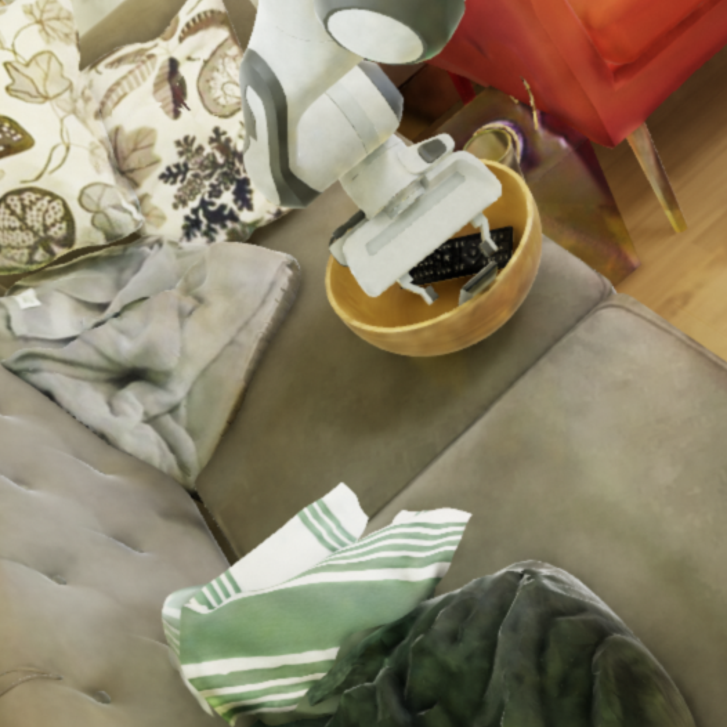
As far as I can tell, the grey cloth @ (97,319) is 1.41 meters from the camera.
The z-distance from the camera to pixel (192,527) is 1.24 meters.
The estimated distance from pixel (42,440) to the grey cloth @ (97,319) is 0.25 meters.
From the lens, pixel (353,241) is about 1.13 meters away.
